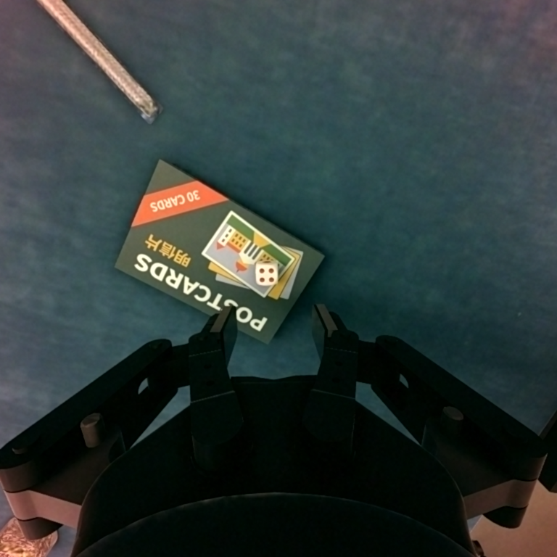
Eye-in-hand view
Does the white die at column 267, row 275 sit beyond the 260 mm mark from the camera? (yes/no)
No
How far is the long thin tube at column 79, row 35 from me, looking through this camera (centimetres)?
17.2
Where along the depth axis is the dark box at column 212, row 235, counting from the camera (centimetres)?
19.8
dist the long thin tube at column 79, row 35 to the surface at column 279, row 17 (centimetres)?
13.9
